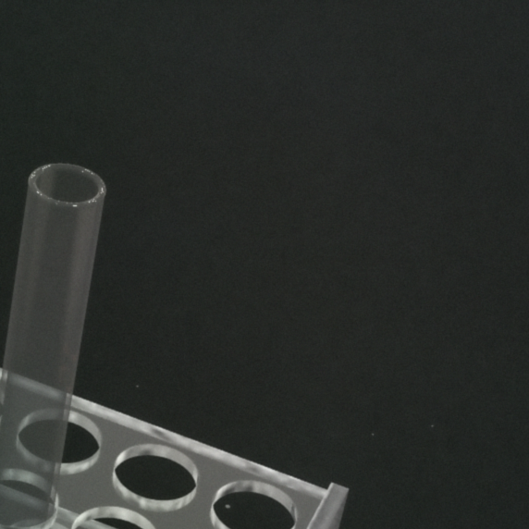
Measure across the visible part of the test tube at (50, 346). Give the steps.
Real size ≈ 1.5 cm
Endpoints: (6, 340), (79, 350)
Size in pixels = √((79 - 6)² + (350 - 340)²) = 74 px
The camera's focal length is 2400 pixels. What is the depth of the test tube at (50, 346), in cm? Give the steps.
Depth = focal length · real size / size in pixels = 2400 · 1.5 / 74 = 48.6 cm
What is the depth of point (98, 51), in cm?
82.9
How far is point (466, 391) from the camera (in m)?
0.708
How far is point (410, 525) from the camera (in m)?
0.654
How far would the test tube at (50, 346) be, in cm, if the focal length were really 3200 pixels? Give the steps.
Depth = focal length · real size / size in pixels = 3200 · 1.5 / 74 = 64.9 cm
